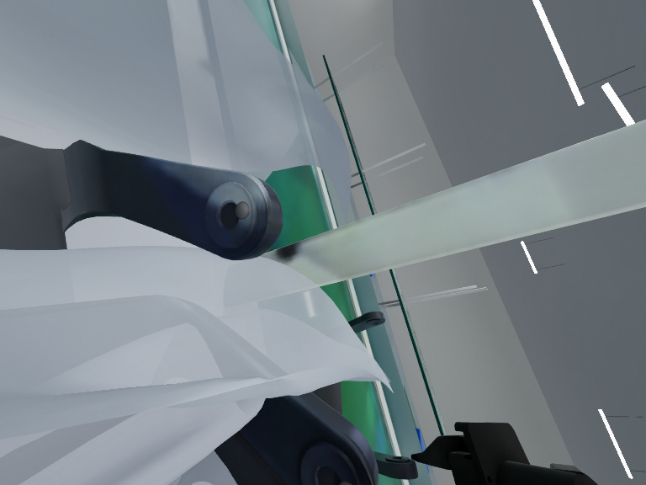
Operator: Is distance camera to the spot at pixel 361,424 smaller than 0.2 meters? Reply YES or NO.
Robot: NO
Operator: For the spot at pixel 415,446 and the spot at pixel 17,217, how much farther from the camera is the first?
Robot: 0.695 meters
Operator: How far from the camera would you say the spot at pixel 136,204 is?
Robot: 0.103 meters
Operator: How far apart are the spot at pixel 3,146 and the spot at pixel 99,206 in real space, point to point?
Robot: 0.041 meters
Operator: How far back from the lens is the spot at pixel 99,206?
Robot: 0.113 meters
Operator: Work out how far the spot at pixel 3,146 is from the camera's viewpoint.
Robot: 0.094 meters
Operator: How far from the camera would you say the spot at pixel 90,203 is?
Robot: 0.112 meters
